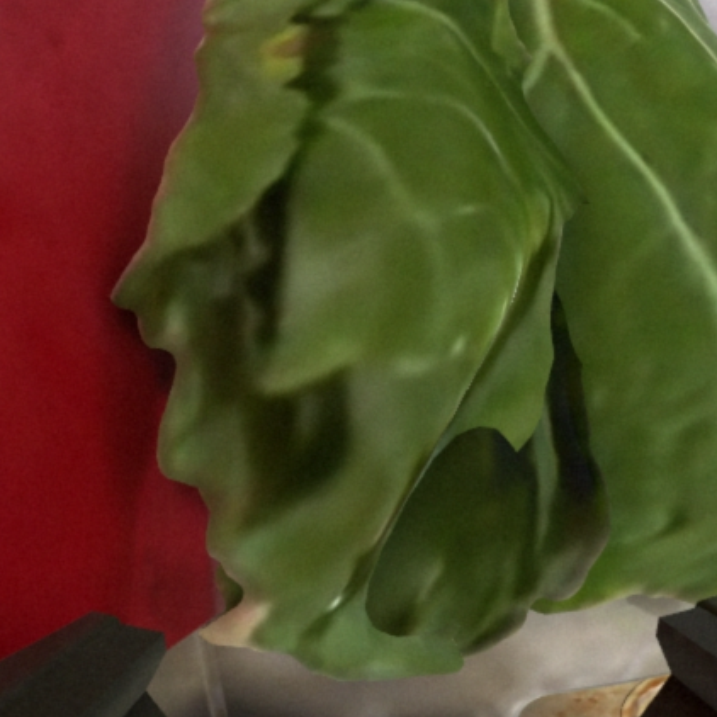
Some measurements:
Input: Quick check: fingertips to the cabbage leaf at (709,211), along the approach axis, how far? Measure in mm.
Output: Approximately 11 mm.
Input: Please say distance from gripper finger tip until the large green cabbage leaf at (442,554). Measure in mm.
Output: Approximately 29 mm.
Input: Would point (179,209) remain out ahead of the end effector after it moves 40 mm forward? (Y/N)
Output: N.
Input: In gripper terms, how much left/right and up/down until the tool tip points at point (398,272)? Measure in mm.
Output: Left by 2 mm; up by 63 mm.
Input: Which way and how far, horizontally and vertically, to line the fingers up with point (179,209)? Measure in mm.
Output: Left by 46 mm; up by 80 mm.
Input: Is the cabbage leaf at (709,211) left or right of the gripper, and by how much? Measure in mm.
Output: Right by 64 mm.
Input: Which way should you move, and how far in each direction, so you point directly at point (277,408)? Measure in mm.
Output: Left by 22 mm; up by 41 mm.
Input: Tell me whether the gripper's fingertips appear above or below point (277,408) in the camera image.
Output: Below.
